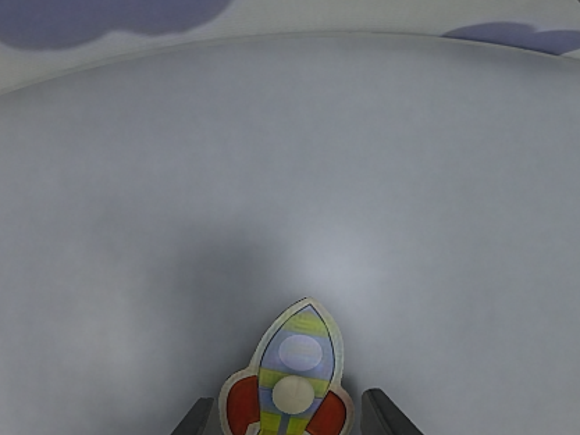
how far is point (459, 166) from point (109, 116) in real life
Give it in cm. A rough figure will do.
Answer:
15
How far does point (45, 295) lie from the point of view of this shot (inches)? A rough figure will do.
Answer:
4
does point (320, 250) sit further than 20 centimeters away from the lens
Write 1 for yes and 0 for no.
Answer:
0
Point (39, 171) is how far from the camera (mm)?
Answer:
115
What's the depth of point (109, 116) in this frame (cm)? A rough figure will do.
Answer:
12
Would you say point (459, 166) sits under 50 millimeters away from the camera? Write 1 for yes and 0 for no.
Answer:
0
